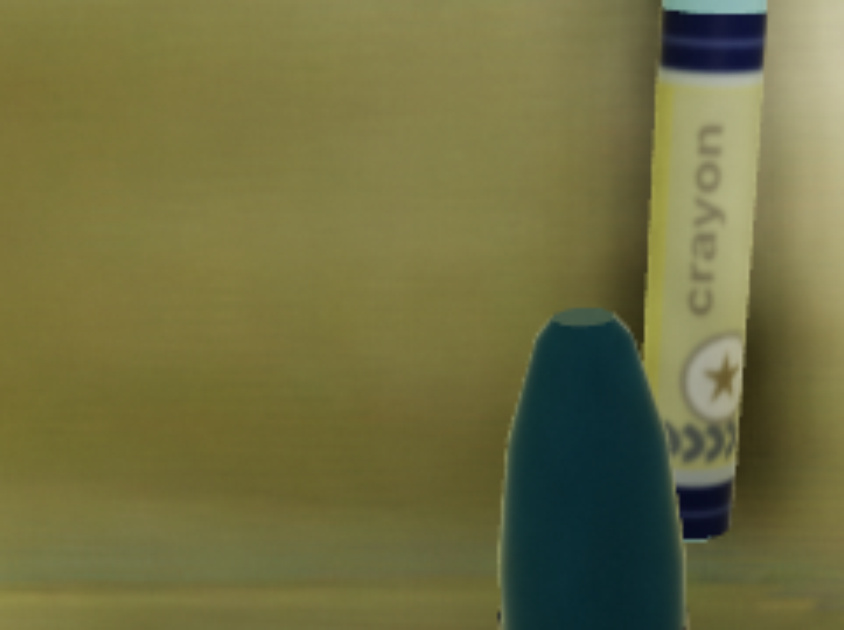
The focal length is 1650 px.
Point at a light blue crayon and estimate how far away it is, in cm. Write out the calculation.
Pixel: (723, 40)
Edge pixels: (652, 173), (756, 178)
Apparent size = √((756 - 652)² + (178 - 173)²) = 104 px
True size ≈ 1.0 cm
Distance from the camera = focal length × true size / apparent size = 1650 × 1.0 / 104 = 15.9 cm
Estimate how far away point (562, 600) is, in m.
0.085
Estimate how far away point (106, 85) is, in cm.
17.0
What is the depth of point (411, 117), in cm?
17.0
